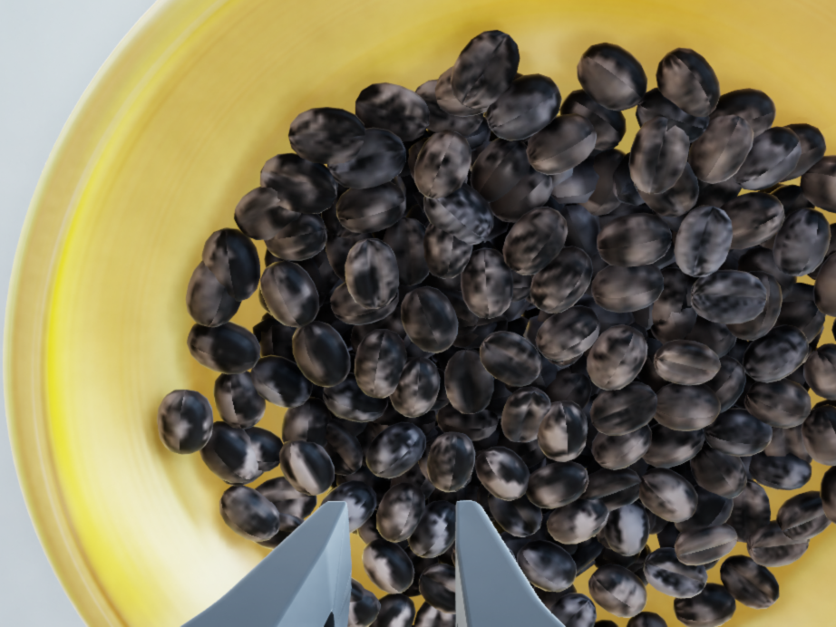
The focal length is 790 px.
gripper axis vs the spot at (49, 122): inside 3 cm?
no
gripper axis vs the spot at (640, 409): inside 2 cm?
no
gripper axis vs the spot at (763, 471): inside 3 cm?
no
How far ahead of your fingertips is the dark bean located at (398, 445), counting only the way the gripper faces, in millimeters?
20 mm
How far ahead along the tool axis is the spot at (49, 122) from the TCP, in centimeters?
5.3 cm
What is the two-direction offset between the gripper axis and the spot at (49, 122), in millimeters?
left: 66 mm / up: 48 mm
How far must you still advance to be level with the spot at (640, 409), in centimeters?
2.0 cm
